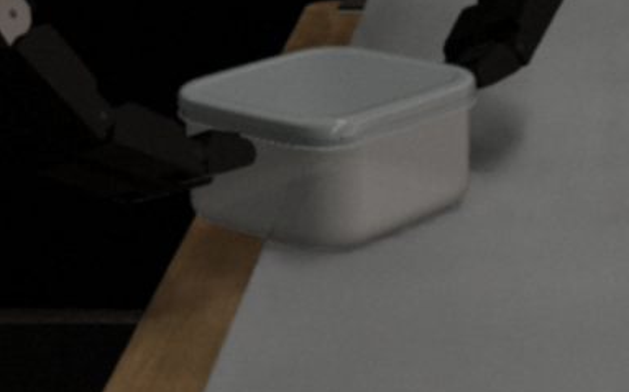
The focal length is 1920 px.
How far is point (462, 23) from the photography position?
39.76 inches

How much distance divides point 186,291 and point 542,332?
0.185 m

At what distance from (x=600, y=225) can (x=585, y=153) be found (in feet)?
0.376

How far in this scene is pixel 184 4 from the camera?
7.914 feet

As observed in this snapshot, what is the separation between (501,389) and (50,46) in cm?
22.7

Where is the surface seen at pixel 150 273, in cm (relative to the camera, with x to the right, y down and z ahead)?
(-21.6, 10.1, 252.0)

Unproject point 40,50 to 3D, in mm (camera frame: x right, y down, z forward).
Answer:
(-110, -59, 767)

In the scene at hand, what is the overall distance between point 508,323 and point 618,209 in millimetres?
153

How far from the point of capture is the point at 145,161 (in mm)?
806

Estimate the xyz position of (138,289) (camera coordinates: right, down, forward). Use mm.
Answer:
(-232, 123, 2530)

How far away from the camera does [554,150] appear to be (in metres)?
1.009

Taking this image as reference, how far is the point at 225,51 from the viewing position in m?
2.396

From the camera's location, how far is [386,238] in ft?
2.906

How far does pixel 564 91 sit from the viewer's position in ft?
3.673

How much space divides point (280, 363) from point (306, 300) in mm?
65

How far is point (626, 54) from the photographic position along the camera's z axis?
1195 mm

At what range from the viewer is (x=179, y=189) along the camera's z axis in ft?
2.797

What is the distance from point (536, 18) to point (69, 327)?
1.848ft
